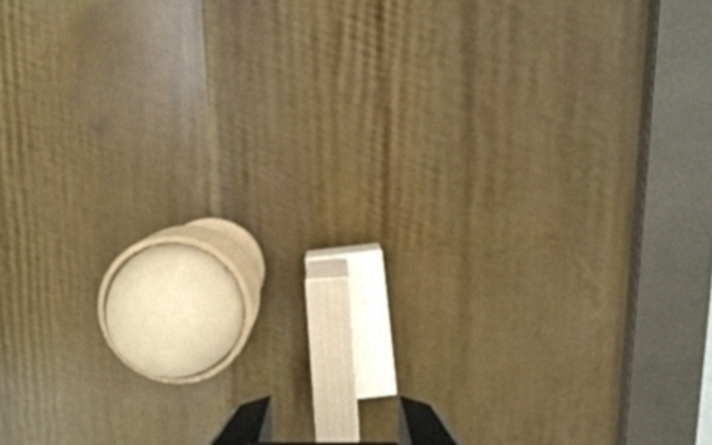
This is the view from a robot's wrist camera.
I'd like to know the distance between point (485, 283) and point (480, 161). (Unit: meters) Digits only.
0.051
Compared with the cream ovoid at (169, 298), is the wooden block at (322, 293) closer to the camera? Answer yes or no.
no
Where along the depth axis is point (85, 399), counting from the camera? (Unit: meters) Digits only.
0.240
How far into the scene is point (460, 187), counting from the camera? (Unit: meters) Digits only.
0.232
camera to point (480, 73) distance pls
(Unit: meters) Digits only.
0.226
Is point (79, 387) nearer than 0.4 m to the camera or not? Answer yes or no.
yes
Depth reading at point (480, 161)? (Unit: meters) Digits only.
0.231
Point (530, 291) is how far from the camera? (Unit: meters) Digits only.
0.240
